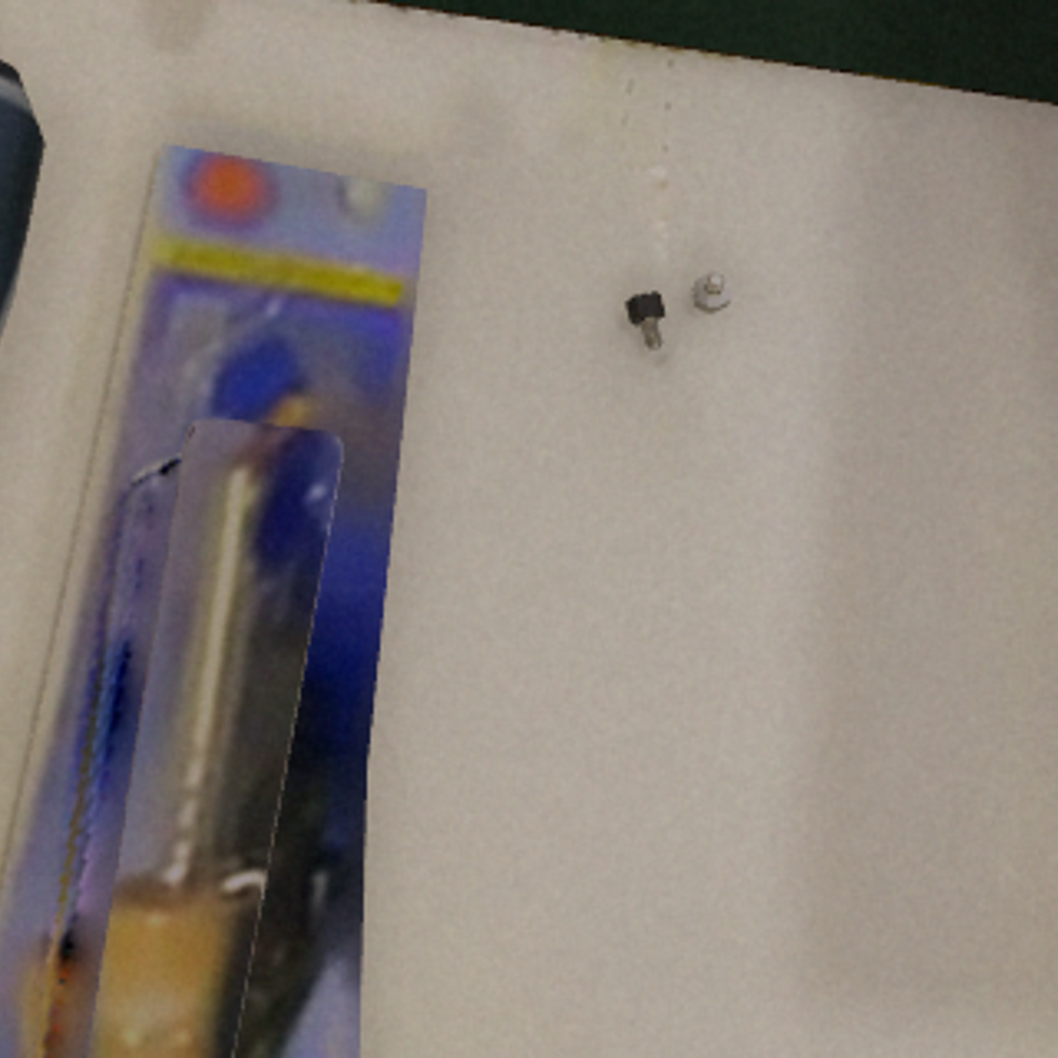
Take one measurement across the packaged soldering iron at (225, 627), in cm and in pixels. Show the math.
Actual size: about 6.1 cm
Endpoints: (63, 599), (379, 654)
Apparent size = sqrt((379 - 63)^2 + (654 - 599)^2) = 321 px
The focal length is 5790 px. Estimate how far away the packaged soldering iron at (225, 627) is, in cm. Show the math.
Distance from the camera = focal length * actual size / apparent size = 5790 * 6.1 / 321 = 110.0 cm
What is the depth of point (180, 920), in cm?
106.6
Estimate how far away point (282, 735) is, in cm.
107.6
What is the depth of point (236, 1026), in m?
1.062
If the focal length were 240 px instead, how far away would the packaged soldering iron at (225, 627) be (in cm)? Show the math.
Distance from the camera = focal length * actual size / apparent size = 240 * 6.1 / 321 = 4.6 cm
